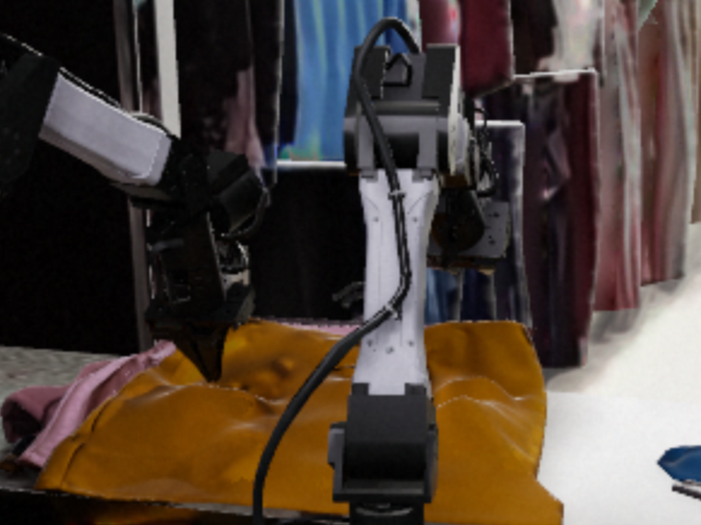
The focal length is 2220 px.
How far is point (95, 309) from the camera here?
3448 millimetres

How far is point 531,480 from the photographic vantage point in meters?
2.080

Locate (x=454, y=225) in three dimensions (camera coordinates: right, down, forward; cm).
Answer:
(10.4, -3.8, 223.0)

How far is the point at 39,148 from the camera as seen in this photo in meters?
3.407

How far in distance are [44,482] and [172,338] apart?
217mm

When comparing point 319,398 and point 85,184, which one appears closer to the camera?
point 319,398

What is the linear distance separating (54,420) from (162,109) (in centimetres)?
132.1

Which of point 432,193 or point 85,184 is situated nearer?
point 432,193

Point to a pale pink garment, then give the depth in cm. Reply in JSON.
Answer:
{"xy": [32, 458], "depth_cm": 218.3}

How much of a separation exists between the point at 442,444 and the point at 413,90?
363 mm

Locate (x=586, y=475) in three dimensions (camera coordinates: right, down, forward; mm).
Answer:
(227, 205, 2133)

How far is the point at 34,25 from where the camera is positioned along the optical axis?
335.9 centimetres

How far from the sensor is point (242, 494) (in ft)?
6.859

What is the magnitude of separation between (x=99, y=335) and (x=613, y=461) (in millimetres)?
1441

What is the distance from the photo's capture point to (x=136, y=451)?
218.3cm

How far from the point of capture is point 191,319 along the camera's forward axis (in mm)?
2238

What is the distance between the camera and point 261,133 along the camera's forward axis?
14.241 ft

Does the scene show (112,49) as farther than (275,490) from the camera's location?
Yes
